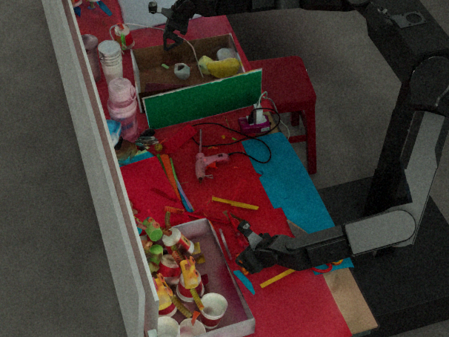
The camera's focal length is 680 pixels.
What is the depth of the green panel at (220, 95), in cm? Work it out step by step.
True size ≈ 40.1 cm
Edges: (146, 114), (261, 85)
Size in pixels = √((261 − 146)² + (114 − 85)²) = 119 px
Distance = focal length × true size / size in pixels = 680 × 40.1 / 119 = 229.1 cm
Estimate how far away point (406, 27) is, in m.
1.74
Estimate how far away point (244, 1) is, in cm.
210.9
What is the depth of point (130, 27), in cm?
260.8
